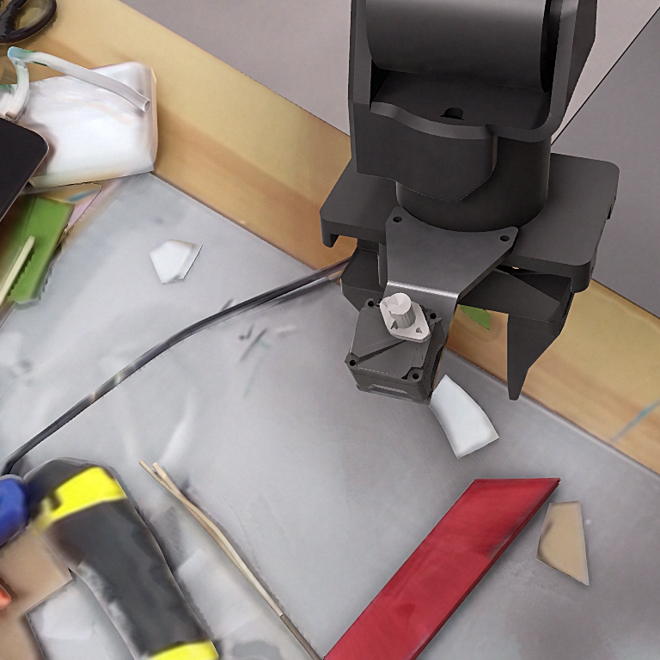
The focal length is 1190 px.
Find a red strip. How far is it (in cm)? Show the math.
Position in the image: (427, 572)
Endpoints: (416, 547), (467, 590)
Apparent size = √((467 - 416)² + (590 - 547)²) = 67 px
True size ≈ 3.3 cm
Depth = focal length × true size / apparent size = 1190 × 3.3 / 67 = 58.6 cm
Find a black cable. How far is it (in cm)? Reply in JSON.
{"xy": [23, 450], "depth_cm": 65.0}
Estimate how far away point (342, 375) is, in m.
0.651
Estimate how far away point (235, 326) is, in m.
0.670
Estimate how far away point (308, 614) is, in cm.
59.8
